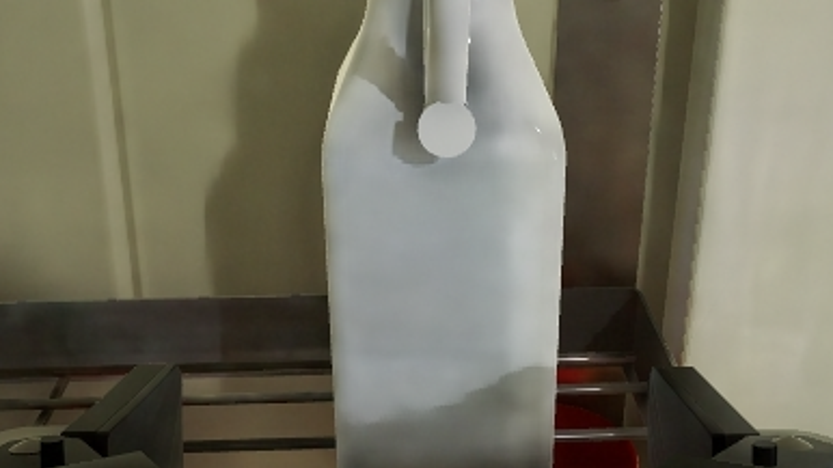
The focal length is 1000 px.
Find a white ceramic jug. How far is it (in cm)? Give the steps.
Location: (426, 378)
Edge pixels: (322, 166), (564, 166)
Size in pixels = 564 - 322 = 242 px
Actual size ≈ 4.5 cm
Distance from the camera = focal length · actual size / size in pixels = 1000 · 4.5 / 242 = 18.6 cm
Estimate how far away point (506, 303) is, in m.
0.19
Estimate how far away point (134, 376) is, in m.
0.15
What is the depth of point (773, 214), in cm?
24.9
